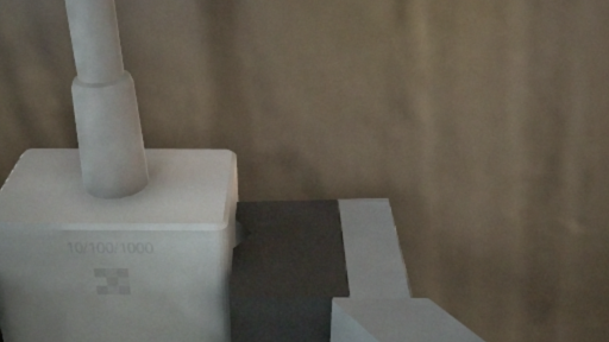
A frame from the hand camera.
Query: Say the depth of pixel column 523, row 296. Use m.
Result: 0.115 m
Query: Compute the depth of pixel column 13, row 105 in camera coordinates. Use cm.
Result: 9.6 cm
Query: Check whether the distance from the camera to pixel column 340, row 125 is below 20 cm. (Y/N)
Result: Y
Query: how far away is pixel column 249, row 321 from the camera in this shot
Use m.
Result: 0.065 m
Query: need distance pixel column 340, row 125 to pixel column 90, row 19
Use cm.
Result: 4.4 cm
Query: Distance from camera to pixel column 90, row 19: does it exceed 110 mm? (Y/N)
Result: N
